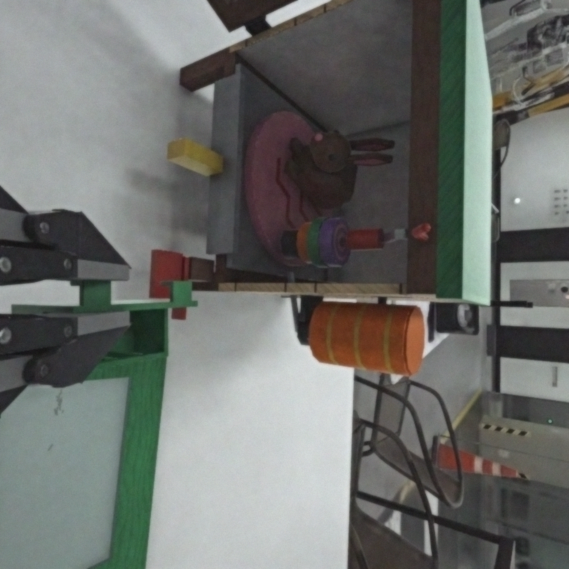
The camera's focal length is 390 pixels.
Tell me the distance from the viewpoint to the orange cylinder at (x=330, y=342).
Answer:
about 26.3 centimetres
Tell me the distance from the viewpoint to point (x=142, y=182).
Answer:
about 29.1 centimetres
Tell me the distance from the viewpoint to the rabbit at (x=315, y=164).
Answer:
about 31.1 centimetres
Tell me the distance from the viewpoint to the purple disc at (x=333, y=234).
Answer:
about 26.7 centimetres
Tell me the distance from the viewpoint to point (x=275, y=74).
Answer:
about 31.3 centimetres
